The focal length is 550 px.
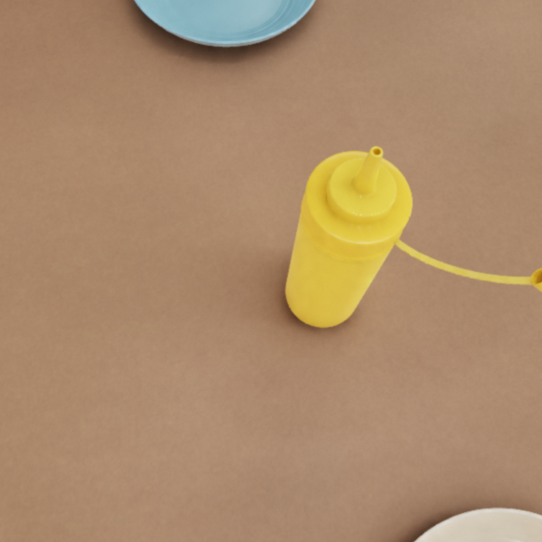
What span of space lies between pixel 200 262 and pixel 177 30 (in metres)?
0.247

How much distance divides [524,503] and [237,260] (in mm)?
290

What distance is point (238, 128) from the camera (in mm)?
520

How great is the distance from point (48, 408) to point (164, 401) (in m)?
0.086

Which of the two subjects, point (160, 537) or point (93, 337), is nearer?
point (160, 537)

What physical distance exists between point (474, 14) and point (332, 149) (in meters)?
0.242

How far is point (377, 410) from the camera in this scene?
428mm

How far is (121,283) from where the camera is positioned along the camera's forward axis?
1.499 ft

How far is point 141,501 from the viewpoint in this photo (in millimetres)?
396

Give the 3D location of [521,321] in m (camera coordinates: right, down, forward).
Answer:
(0.212, 0.043, 0.461)

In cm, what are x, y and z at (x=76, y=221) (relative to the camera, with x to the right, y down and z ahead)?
(-16.8, -4.3, 47.6)

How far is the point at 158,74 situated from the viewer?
0.539 m

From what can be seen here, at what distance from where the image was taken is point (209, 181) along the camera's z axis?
497 millimetres

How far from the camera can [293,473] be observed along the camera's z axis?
1.339 ft

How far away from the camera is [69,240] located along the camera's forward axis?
46.9cm

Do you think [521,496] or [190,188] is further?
[190,188]

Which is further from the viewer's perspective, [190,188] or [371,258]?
[190,188]
